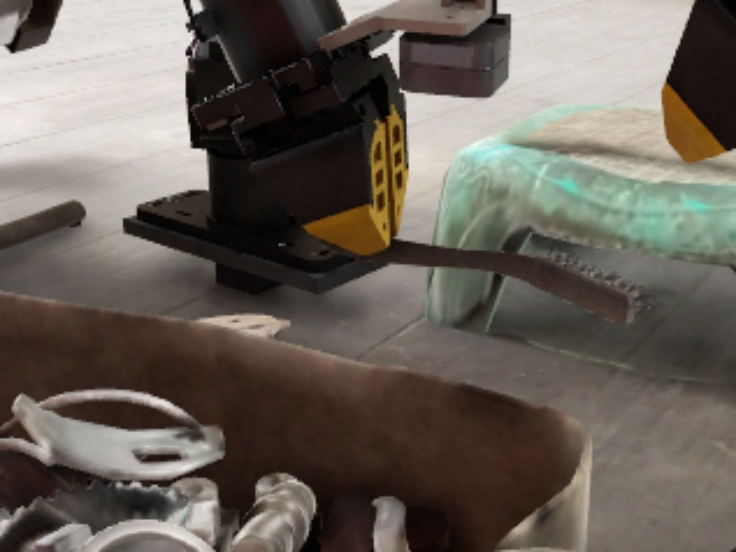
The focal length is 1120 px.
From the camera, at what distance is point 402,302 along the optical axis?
85.9 centimetres

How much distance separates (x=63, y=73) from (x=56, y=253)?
0.80 metres

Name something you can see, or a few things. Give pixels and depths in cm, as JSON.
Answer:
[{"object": "dark wire brush", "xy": [569, 284], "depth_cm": 51.4}]

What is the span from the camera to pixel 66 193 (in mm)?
1125

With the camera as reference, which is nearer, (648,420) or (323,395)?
(323,395)

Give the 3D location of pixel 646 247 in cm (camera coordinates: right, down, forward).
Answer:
(17.8, -1.9, 70.1)

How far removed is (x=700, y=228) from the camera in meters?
0.69

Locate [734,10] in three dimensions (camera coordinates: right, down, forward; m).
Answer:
(0.133, -0.096, 0.396)

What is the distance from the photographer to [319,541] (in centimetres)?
38.5

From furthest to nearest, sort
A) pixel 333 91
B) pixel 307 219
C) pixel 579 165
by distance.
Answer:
pixel 579 165
pixel 307 219
pixel 333 91

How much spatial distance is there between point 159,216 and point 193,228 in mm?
40

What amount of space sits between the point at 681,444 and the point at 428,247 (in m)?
0.22

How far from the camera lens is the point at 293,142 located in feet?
1.70

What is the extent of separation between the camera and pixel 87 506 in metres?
0.32

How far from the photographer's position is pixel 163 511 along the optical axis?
1.078 feet

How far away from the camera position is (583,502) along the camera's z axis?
1.024 ft

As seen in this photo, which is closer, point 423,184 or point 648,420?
point 648,420

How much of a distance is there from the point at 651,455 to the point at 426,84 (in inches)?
11.19
